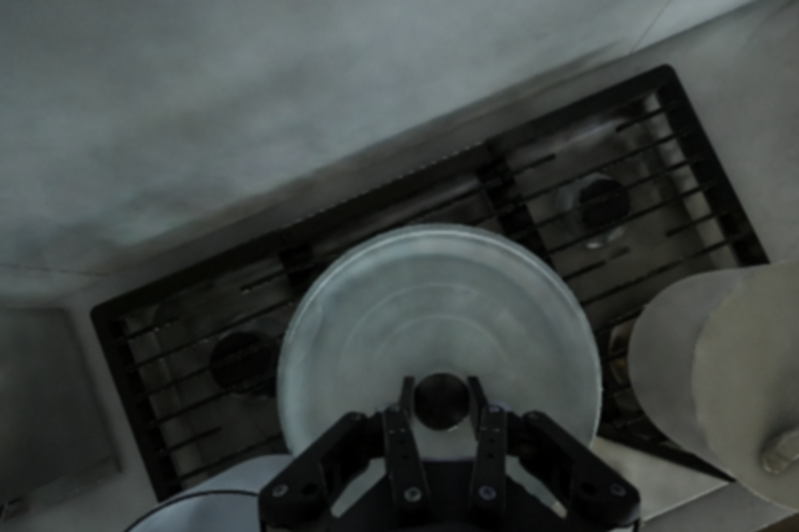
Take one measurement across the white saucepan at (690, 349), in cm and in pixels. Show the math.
Actual span ≈ 16.6 cm
Endpoints: (675, 441), (704, 272)
Apparent span = √((704 − 675)² + (441 − 272)²) = 171 px
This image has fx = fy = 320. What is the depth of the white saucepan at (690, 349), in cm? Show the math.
Depth = focal length × actual span ÷ apparent span = 320 × 16.6 ÷ 171 = 31.1 cm
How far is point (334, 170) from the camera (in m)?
0.416
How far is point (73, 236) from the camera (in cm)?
32.8
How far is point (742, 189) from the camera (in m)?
0.432
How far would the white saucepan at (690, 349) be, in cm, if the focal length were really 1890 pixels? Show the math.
Depth = focal length × actual span ÷ apparent span = 1890 × 16.6 ÷ 171 = 183.5 cm
